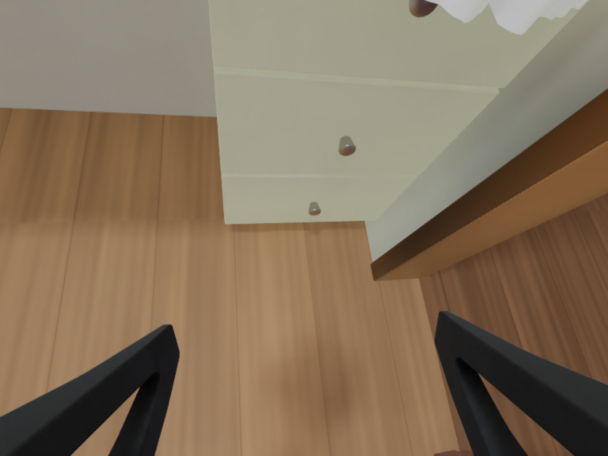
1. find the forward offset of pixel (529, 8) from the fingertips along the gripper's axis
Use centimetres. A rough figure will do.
Around 17 centimetres forward.
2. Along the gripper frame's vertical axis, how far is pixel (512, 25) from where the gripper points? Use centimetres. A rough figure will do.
You'd move 11 centimetres up.
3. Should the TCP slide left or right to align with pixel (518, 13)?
Right, judging by the image.
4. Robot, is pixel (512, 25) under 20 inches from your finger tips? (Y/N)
Y
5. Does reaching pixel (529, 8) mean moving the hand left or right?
Looks like right.
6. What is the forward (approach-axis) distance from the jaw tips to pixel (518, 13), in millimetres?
Approximately 176 millimetres.
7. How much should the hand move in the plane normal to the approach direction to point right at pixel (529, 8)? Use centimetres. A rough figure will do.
Go 15 centimetres right and 12 centimetres up.
